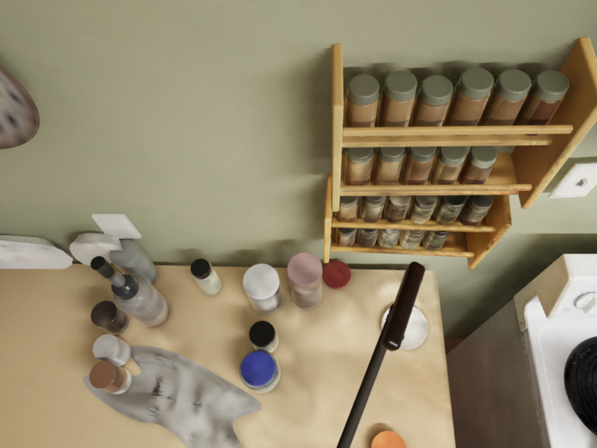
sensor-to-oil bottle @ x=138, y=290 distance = 104.5cm
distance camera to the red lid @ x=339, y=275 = 121.8cm
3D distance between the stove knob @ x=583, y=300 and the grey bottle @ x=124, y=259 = 101.0cm
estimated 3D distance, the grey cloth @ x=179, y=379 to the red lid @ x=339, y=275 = 46.0cm
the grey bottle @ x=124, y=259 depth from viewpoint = 111.7cm
